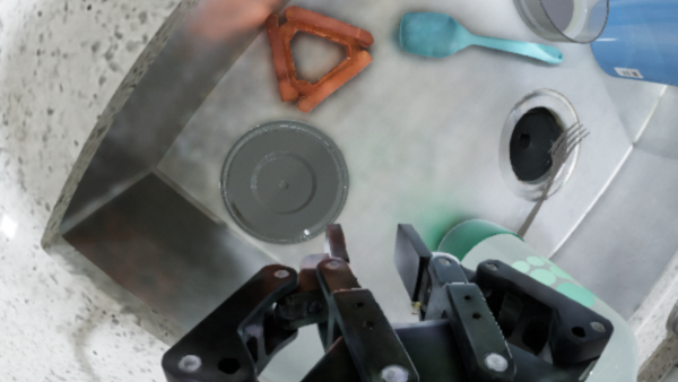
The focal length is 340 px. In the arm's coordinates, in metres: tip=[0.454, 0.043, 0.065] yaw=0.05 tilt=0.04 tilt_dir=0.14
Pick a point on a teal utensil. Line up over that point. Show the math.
Teal utensil: at (414, 27)
Spot straight below the gripper: (335, 175)
Offset right in the picture: about 0.061 m
Offset up in the picture: about 0.127 m
Picture right, in the arm's axes = (cos(yaw), sin(yaw)) = (cos(0.05), sin(0.05)) = (0.999, 0.050)
Picture up, in the arm's axes = (-sin(yaw), cos(yaw)) = (-0.050, 0.999)
Move = offset right * picture right + offset up * picture up = 0.061 * (0.999, 0.050) + 0.127 * (-0.050, 0.999) = (0.055, 0.130) m
Goal = tip + move = (0.454, 0.043) + (0.055, 0.130) = (0.509, 0.173) m
Length of the move = sqrt(0.055^2 + 0.130^2) = 0.141 m
Lined up before the move (within 0.02 m)? 0.141 >= 0.02, so no
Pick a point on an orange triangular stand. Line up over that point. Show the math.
Orange triangular stand: at (280, 61)
Spot straight below the gripper: (335, 175)
Offset right in the picture: about -0.045 m
Offset up in the picture: about 0.092 m
Picture right, in the arm's axes = (cos(yaw), sin(yaw)) = (cos(0.05), sin(0.05)) = (0.999, 0.050)
Picture up, in the arm's axes = (-sin(yaw), cos(yaw)) = (-0.050, 0.999)
Move = offset right * picture right + offset up * picture up = -0.045 * (0.999, 0.050) + 0.092 * (-0.050, 0.999) = (-0.050, 0.090) m
Goal = tip + move = (0.454, 0.043) + (-0.050, 0.090) = (0.404, 0.133) m
Length of the move = sqrt((-0.050)^2 + 0.090^2) = 0.103 m
Lined up before the move (within 0.02 m)? 0.103 >= 0.02, so no
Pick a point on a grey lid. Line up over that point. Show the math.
Grey lid: at (285, 182)
Spot straight below the gripper: (335, 175)
Offset right in the picture: about -0.041 m
Offset up in the picture: about -0.004 m
Picture right, in the arm's axes = (cos(yaw), sin(yaw)) = (cos(0.05), sin(0.05)) = (0.999, 0.050)
Picture up, in the arm's axes = (-sin(yaw), cos(yaw)) = (-0.050, 0.999)
Move = offset right * picture right + offset up * picture up = -0.041 * (0.999, 0.050) + (-0.004) * (-0.050, 0.999) = (-0.041, -0.006) m
Goal = tip + move = (0.454, 0.043) + (-0.041, -0.006) = (0.413, 0.037) m
Length of the move = sqrt((-0.041)^2 + (-0.006)^2) = 0.041 m
Lined up before the move (within 0.02 m)? 0.041 >= 0.02, so no
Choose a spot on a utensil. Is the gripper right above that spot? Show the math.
Utensil: at (529, 220)
Spot straight below the gripper: (335, 175)
Offset right in the picture: about 0.209 m
Offset up in the picture: about -0.045 m
Picture right, in the arm's axes = (cos(yaw), sin(yaw)) = (cos(0.05), sin(0.05)) = (0.999, 0.050)
Picture up, in the arm's axes = (-sin(yaw), cos(yaw)) = (-0.050, 0.999)
Move = offset right * picture right + offset up * picture up = 0.209 * (0.999, 0.050) + (-0.045) * (-0.050, 0.999) = (0.211, -0.035) m
Goal = tip + move = (0.454, 0.043) + (0.211, -0.035) = (0.665, 0.008) m
Length of the move = sqrt(0.211^2 + (-0.035)^2) = 0.214 m
Lined up (within 0.02 m)? 0.214 >= 0.02, so no
